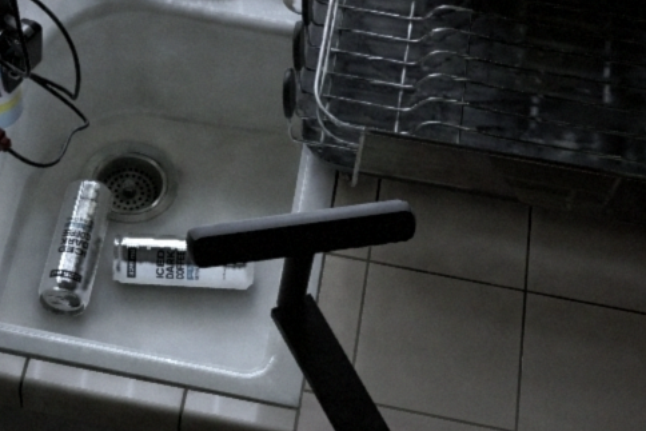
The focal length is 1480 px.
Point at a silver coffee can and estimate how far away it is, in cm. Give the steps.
Location: (88, 198)
Opposite edges: (59, 314), (93, 178)
Size in pixels = sqrt((93 - 59)^2 + (314 - 178)^2) = 140 px
True size: about 16.1 cm
Distance = focal length * true size / size in pixels = 1480 * 16.1 / 140 = 170.2 cm
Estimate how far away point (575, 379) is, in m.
1.401
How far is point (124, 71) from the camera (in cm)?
176.5
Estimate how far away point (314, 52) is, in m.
1.609
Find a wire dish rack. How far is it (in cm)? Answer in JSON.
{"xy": [389, 102], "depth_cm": 157.5}
